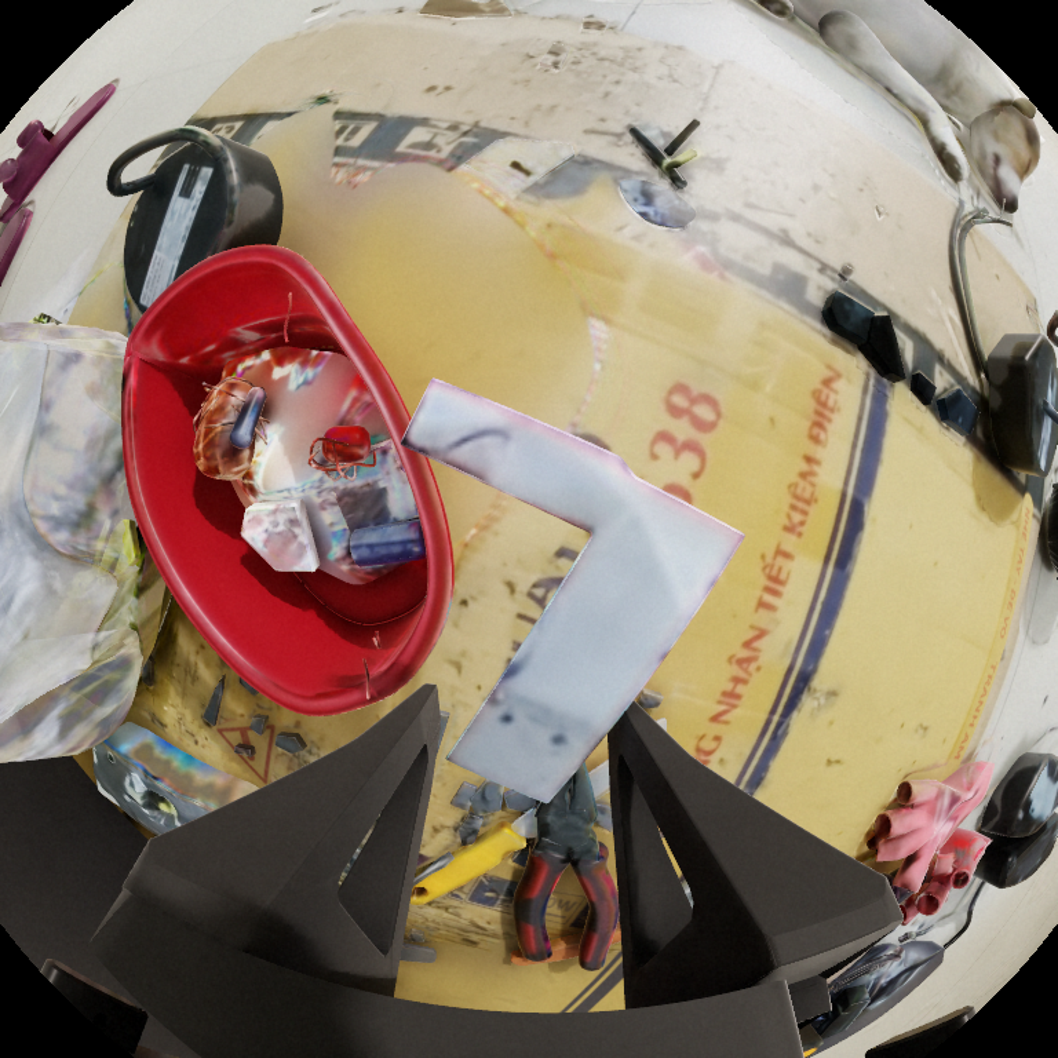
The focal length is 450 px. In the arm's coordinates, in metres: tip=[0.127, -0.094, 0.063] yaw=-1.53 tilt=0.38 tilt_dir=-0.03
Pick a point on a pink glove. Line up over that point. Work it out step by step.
Pink glove: pixel (941, 813)
Where the gripper would land: (523, 611)
Error right in the image ≈ 0.351 m
Error up in the image ≈ -0.176 m
Image right, in the arm's axes = (cos(yaw), sin(yaw)) = (cos(-1.53), sin(-1.53)) = (0.041, -0.999)
Image up, in the arm's axes = (-sin(yaw), cos(yaw)) = (0.999, 0.041)
Move = error right · image right + error up · image up = 0.351 · (0.041, -0.999) + (-0.176) · (0.999, 0.041) = (-0.161, -0.358) m
Goal = tip + move = (0.127, -0.094) + (-0.161, -0.358) = (-0.034, -0.452) m
Length of the move = √((-0.161)² + (-0.358)²) = 0.393 m
Already lined up (within 0.02 m)? 0.393 ≥ 0.02, so no
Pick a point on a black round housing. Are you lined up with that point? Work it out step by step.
Black round housing: pixel (189, 225)
Where the gripper would land: (523, 611)
Error right in the image ≈ -0.194 m
Error up in the image ≈ 0.202 m
Image right, in the arm's axes = (cos(yaw), sin(yaw)) = (cos(-1.53), sin(-1.53)) = (0.041, -0.999)
Image up, in the arm's axes = (-sin(yaw), cos(yaw)) = (0.999, 0.041)
Move = error right · image right + error up · image up = -0.194 · (0.041, -0.999) + 0.202 · (0.999, 0.041) = (0.194, 0.202) m
Goal = tip + move = (0.127, -0.094) + (0.194, 0.202) = (0.321, 0.108) m
Length of the move = √(0.194² + 0.202²) = 0.280 m
Lined up (within 0.02 m)? 0.280 ≥ 0.02, so no
